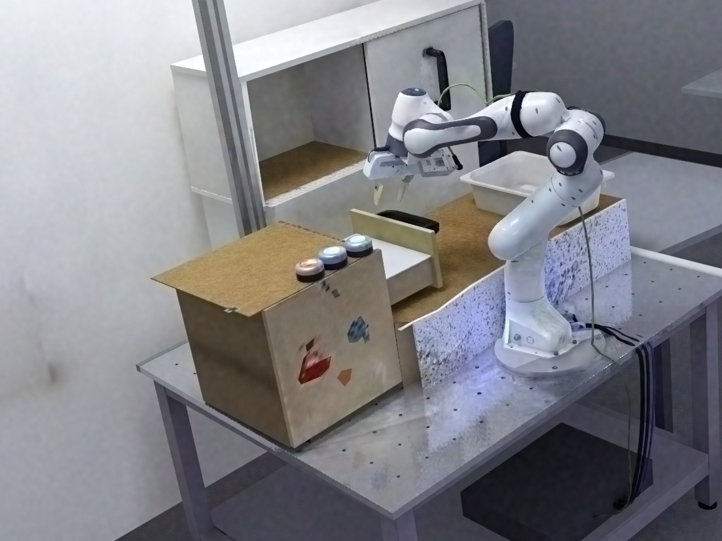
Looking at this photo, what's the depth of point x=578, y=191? It's 2.98 m away.
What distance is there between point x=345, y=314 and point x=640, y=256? ~1.19 m
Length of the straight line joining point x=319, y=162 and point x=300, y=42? About 0.38 m, straight-line.
